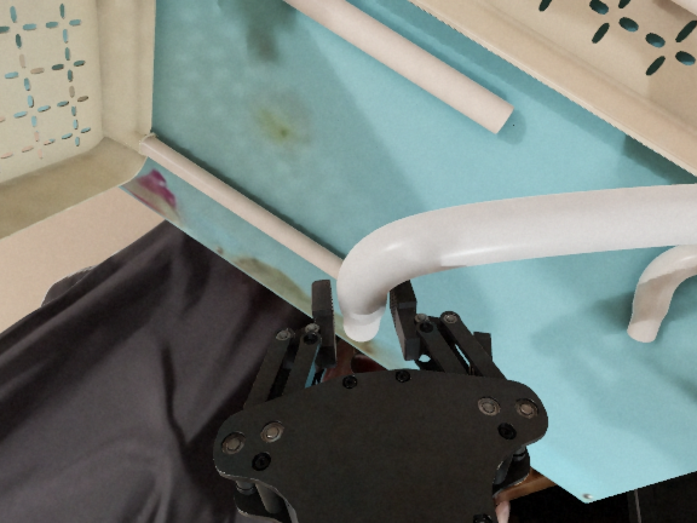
The white frame rod at pixel (343, 24) and the spot at (232, 338): which one is nearer to the camera?
The white frame rod at pixel (343, 24).

How far off is the spot at (138, 134) from whoever took this picture?
About 37.7 centimetres.

Give an estimate of the distance between the white frame rod at pixel (343, 24) and the spot at (488, 413).
About 23.6 centimetres.

Pick the nearer of the spot at (200, 138) and the spot at (334, 153).
The spot at (334, 153).

Which of the spot at (488, 413) and the spot at (294, 193) is at the greater distance from the camera?
The spot at (294, 193).

